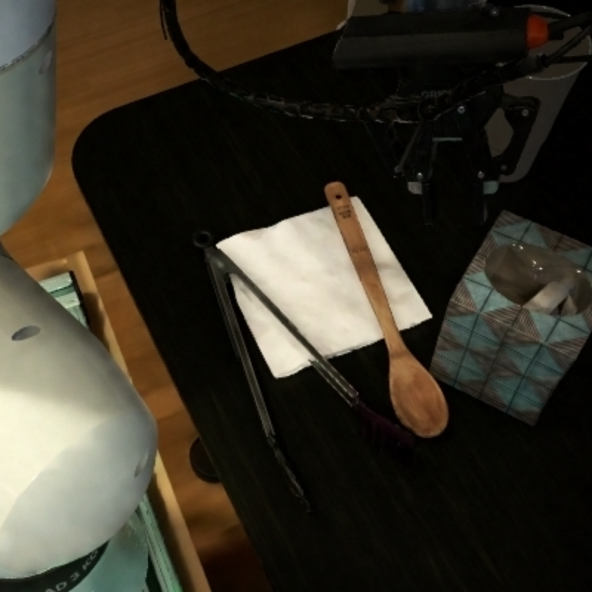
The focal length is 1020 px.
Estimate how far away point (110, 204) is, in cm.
108.5
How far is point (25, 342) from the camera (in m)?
0.439
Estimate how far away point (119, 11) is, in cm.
231.2
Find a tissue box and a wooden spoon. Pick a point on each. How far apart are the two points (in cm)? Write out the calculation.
Tissue box: pixel (478, 342), depth: about 87.6 cm
Wooden spoon: pixel (404, 379), depth: about 95.0 cm
Offset in the image plane: about 6.3 cm
Depth offset = 95.0 - 87.6 = 7.4 cm
Straight-line distance = sqrt(offset in the image plane^2 + depth offset^2) = sqrt(6.3^2 + 7.4^2) = 9.7 cm
